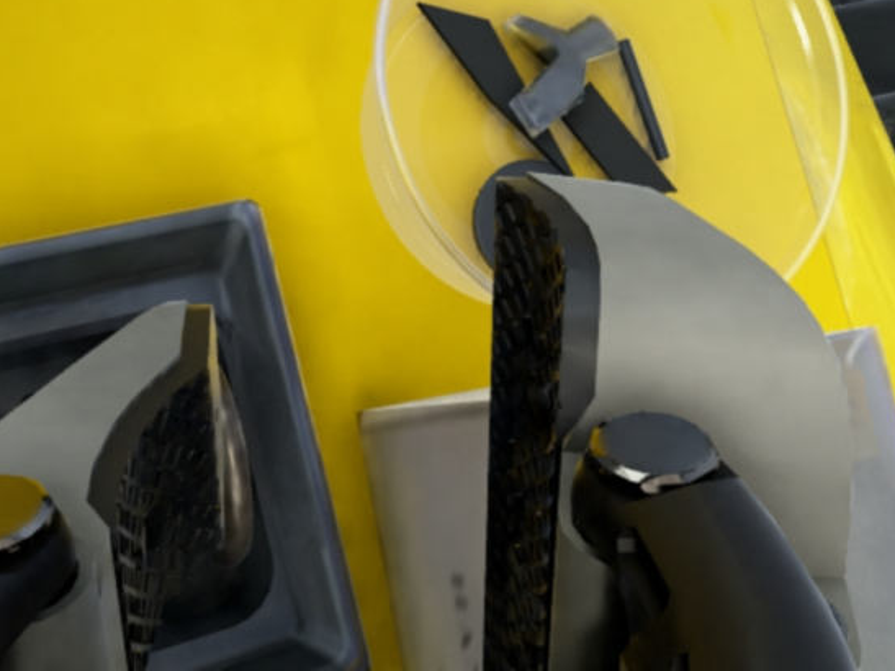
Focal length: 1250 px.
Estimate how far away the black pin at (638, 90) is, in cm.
39.4
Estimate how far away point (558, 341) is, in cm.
9.4
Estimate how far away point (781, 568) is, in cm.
6.6
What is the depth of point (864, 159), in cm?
47.5
